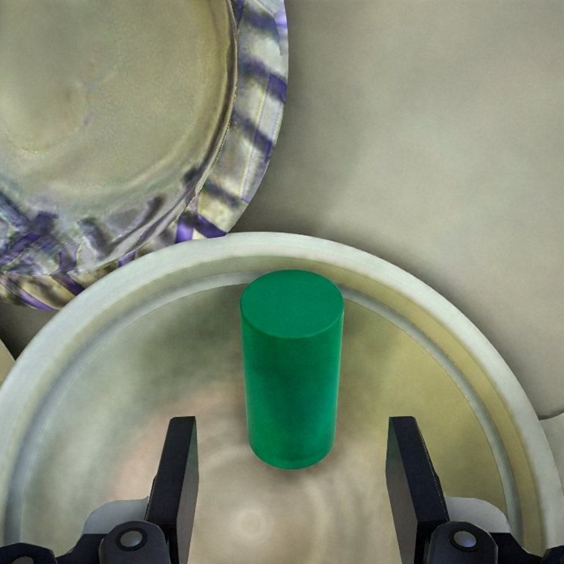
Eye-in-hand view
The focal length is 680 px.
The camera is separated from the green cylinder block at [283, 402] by 0.196m.
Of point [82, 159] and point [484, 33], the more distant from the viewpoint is point [82, 159].
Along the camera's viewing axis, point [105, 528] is 0.133m out.
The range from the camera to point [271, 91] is 0.183m.
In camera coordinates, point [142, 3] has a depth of 0.219m.
